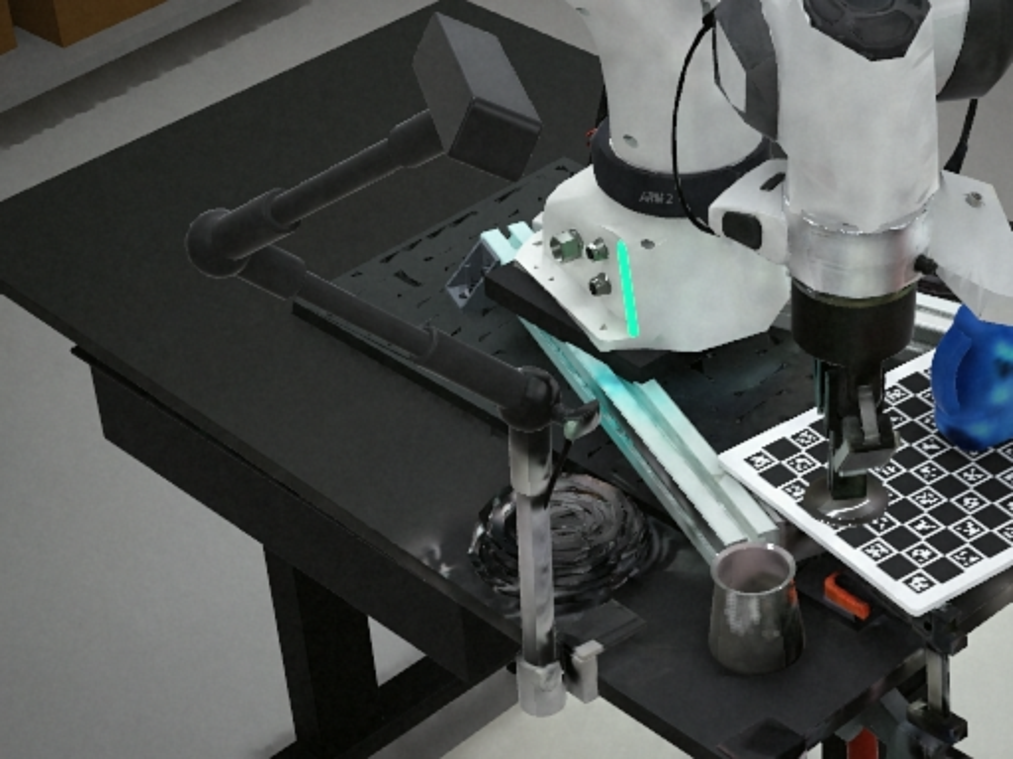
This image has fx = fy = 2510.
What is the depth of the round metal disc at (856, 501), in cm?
158.4
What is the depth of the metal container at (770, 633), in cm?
161.1
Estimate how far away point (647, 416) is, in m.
1.78
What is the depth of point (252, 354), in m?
2.00
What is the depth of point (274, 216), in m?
1.30
